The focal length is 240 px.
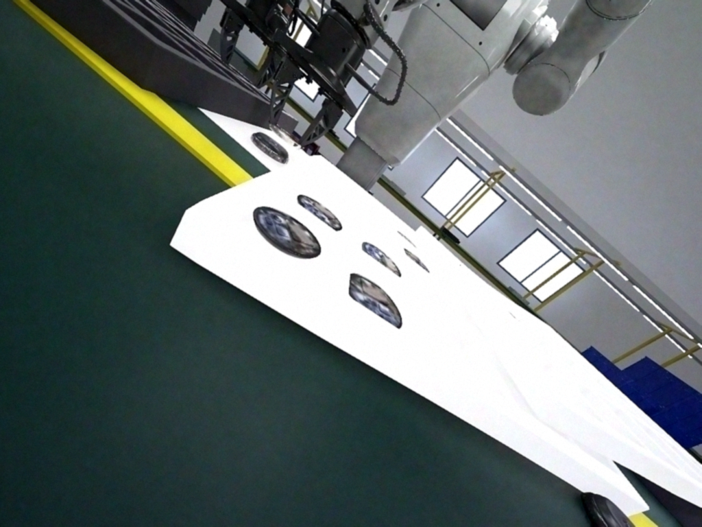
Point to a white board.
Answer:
(591, 408)

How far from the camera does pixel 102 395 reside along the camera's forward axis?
0.203 feet

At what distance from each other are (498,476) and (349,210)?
243 mm

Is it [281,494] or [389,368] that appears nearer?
[281,494]

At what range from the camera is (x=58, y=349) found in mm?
63

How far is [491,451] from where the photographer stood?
0.16m

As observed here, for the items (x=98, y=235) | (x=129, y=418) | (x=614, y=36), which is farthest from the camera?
(x=614, y=36)

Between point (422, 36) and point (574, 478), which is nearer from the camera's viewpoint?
point (574, 478)

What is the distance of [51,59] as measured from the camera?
16.3 centimetres

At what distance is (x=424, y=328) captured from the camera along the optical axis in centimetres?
17.2

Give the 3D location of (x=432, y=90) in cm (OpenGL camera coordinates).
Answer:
(17.1, 36.1, -50.9)

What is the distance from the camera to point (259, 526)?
6.3 centimetres

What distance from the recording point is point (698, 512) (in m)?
0.29

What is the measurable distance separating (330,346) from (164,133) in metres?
0.21

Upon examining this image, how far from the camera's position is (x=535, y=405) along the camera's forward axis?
7.52 inches

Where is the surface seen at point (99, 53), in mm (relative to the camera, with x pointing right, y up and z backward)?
(-210, 176, -203)

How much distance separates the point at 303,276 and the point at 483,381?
0.567 ft

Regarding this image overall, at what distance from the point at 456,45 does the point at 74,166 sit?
62.2 centimetres
